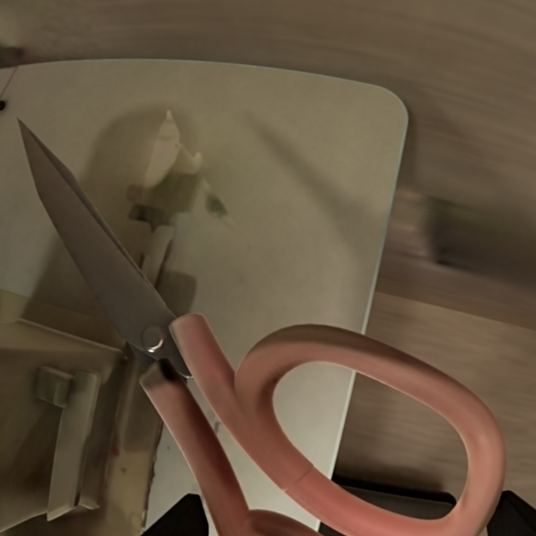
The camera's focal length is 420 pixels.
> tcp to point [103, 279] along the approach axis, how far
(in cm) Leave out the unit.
2.6
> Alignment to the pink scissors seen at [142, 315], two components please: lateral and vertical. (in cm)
left: 5.0 and up: 4.3
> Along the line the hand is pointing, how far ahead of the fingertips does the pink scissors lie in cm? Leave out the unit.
2.2
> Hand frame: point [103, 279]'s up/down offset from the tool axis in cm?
up: 5.1
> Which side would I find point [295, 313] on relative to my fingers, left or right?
left
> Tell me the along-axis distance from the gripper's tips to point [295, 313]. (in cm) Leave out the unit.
17.5
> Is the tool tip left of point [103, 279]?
No
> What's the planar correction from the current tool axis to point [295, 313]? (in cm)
left: 2.7 and down: 2.5
